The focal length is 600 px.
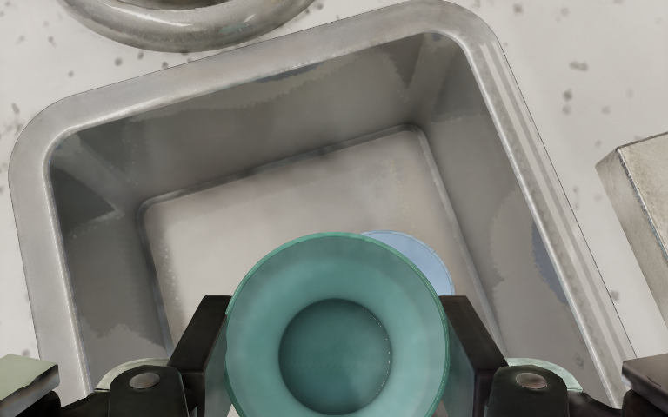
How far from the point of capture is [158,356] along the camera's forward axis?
0.253 meters

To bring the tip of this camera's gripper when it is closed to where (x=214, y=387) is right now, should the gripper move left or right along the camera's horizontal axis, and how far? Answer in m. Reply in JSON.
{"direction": "left", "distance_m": 0.023}

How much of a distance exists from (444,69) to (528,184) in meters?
0.063

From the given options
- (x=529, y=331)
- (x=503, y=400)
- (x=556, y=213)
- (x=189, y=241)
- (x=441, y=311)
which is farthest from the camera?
(x=189, y=241)

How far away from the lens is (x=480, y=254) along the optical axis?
0.261 m

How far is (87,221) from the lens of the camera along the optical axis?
23.2cm

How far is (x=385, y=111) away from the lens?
0.275 meters

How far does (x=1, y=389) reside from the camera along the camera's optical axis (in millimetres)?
84

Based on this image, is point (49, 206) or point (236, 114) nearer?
point (49, 206)

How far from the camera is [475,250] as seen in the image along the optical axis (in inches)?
10.46

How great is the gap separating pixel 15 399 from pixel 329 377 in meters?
0.113

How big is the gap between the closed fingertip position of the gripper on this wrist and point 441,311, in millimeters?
28

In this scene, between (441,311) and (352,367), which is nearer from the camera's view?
(441,311)

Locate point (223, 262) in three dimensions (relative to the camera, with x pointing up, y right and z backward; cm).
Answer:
(-2.5, -5.0, -27.5)

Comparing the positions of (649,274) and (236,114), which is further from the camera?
(236,114)

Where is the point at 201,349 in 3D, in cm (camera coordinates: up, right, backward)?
(-2.6, -2.4, -11.1)

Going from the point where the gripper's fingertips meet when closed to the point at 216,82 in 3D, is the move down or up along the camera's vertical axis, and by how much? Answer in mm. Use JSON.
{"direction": "up", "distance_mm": 74}

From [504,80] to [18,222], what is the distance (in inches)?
7.13

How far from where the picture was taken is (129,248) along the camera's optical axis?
0.856 feet

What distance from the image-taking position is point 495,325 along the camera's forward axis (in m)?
0.265

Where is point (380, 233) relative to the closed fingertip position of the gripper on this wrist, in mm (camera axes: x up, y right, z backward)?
(19, 16, -68)

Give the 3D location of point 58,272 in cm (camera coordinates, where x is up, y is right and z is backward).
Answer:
(-2.2, -9.3, -20.5)

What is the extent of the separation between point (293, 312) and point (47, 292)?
3.41 inches

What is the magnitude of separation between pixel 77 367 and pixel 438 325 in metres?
0.128

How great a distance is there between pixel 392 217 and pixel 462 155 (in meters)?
0.046

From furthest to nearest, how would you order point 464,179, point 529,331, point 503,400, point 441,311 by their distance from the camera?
1. point 464,179
2. point 529,331
3. point 441,311
4. point 503,400

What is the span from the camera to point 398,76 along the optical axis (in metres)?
0.251
